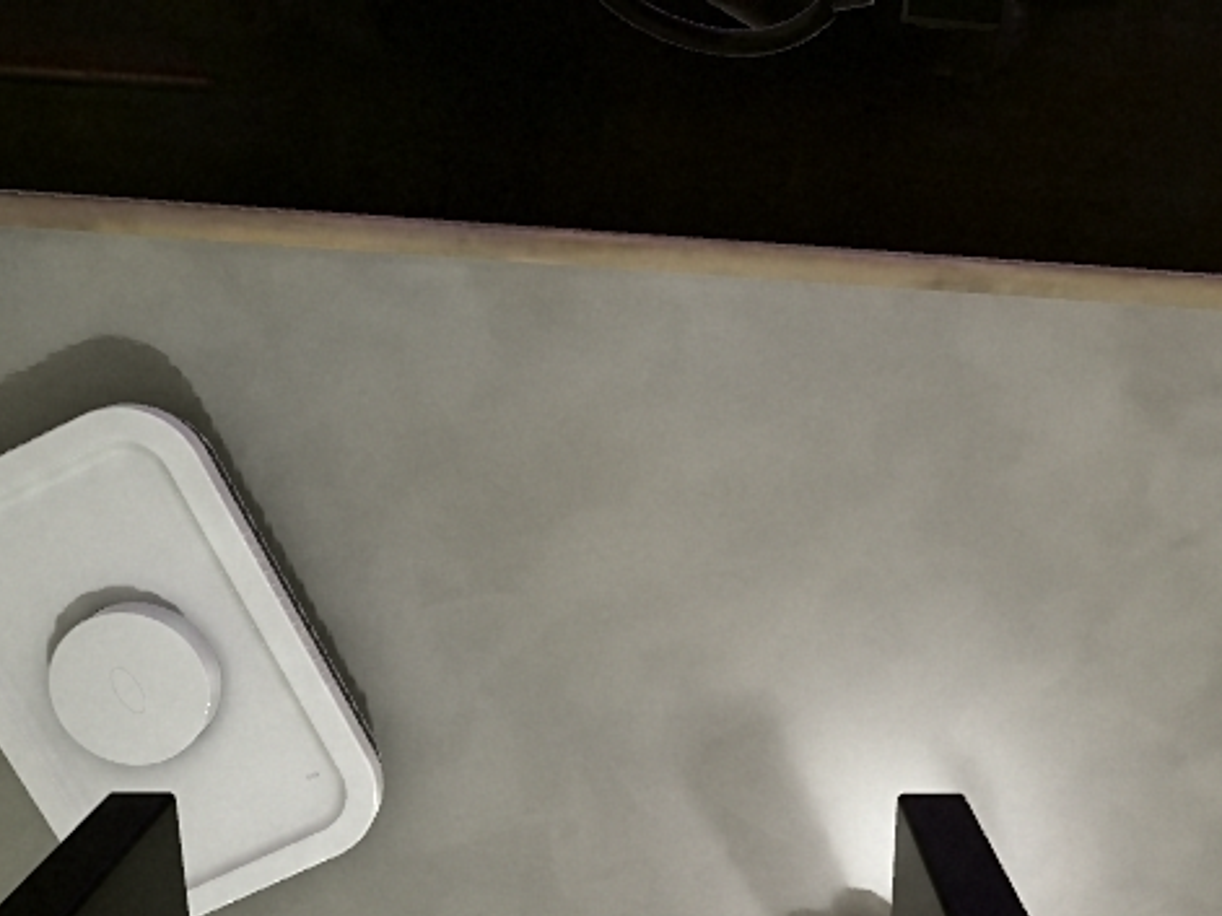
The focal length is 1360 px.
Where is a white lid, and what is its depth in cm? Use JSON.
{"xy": [47, 582], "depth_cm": 42.4}
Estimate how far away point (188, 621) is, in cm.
42.8
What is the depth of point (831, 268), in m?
0.431
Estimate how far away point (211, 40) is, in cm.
111.2
